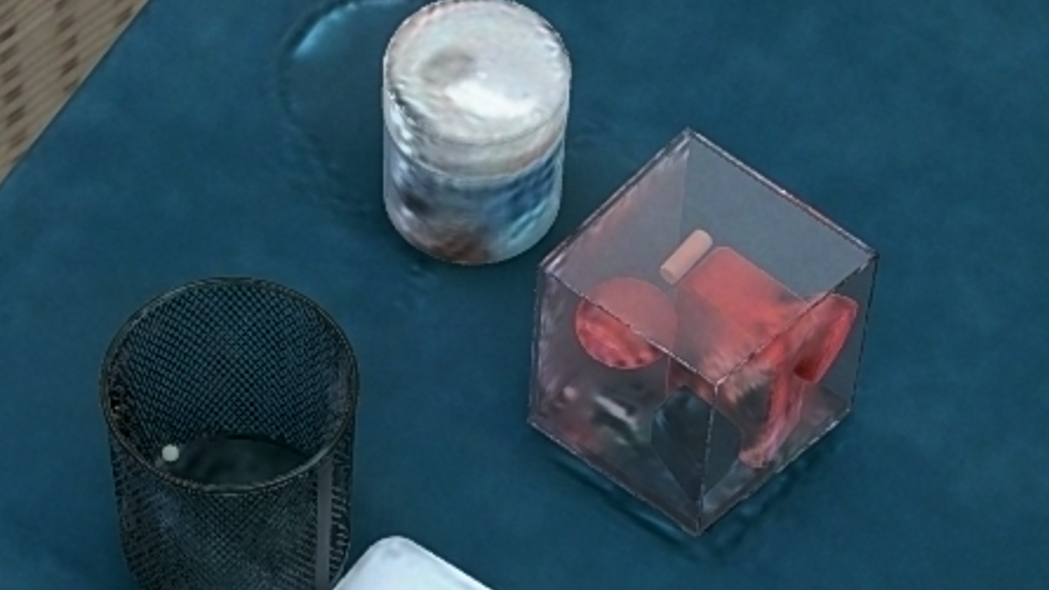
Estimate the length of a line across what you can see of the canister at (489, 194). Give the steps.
Real size ≈ 6.7 cm
Edge pixels: (383, 188), (559, 199)
Apparent size = sqrt((559 - 383)^2 + (199 - 188)^2) = 176 px
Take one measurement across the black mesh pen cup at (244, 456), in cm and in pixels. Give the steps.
Real size ≈ 8.3 cm
Edge pixels: (111, 456), (352, 456)
Apparent size = 352 - 111 = 241 px
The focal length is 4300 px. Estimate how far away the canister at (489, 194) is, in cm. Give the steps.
Depth = focal length * real size / apparent size = 4300 * 6.7 / 176 = 163.7 cm
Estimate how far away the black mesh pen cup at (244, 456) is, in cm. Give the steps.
Depth = focal length * real size / apparent size = 4300 * 8.3 / 241 = 148.1 cm
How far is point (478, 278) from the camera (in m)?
1.64
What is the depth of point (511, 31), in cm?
160.1
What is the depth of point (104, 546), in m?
1.56
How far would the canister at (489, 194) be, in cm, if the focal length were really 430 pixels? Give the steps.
Depth = focal length * real size / apparent size = 430 * 6.7 / 176 = 16.4 cm
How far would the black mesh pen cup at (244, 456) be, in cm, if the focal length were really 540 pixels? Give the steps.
Depth = focal length * real size / apparent size = 540 * 8.3 / 241 = 18.6 cm
